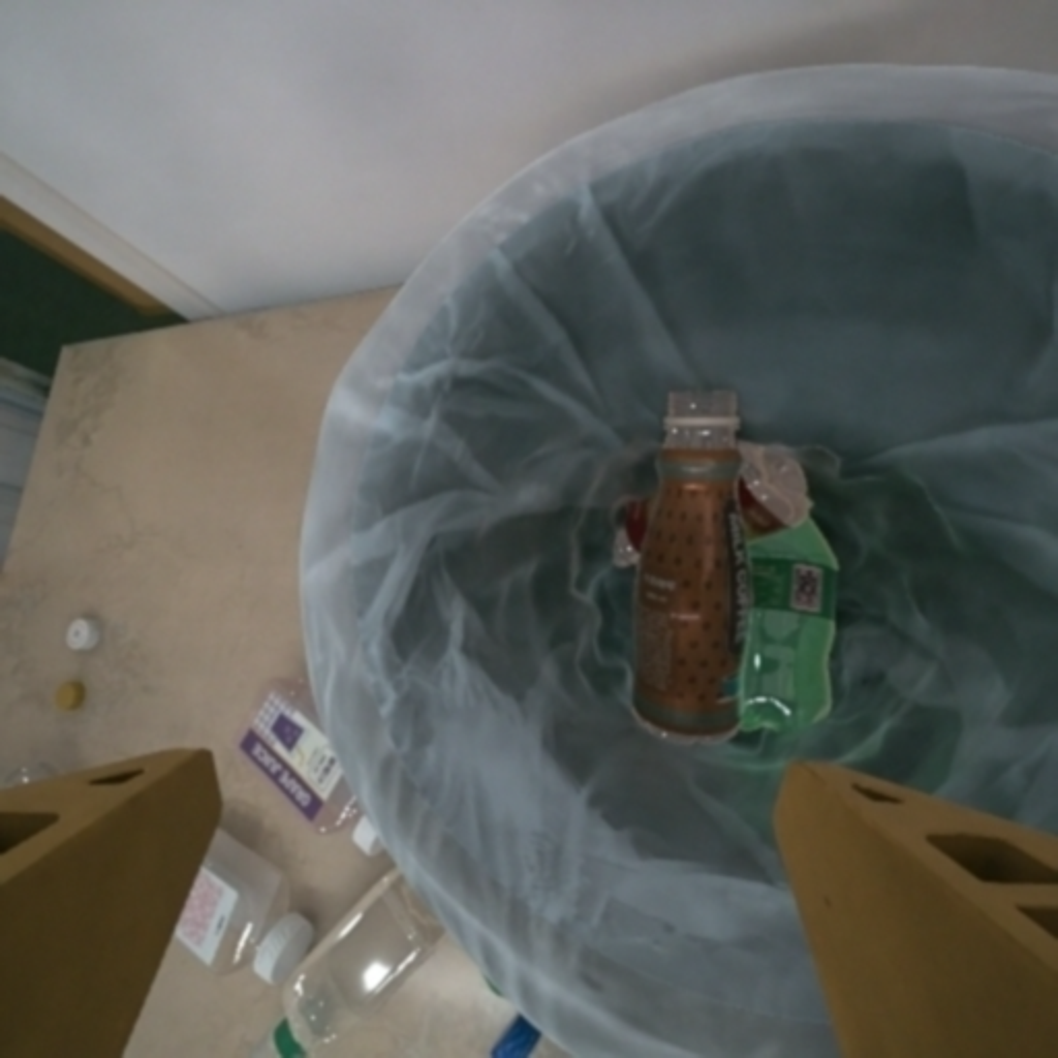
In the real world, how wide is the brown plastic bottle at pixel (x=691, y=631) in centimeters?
5.5
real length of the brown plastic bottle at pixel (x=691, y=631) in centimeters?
17.2
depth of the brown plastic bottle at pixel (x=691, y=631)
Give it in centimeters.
26.6
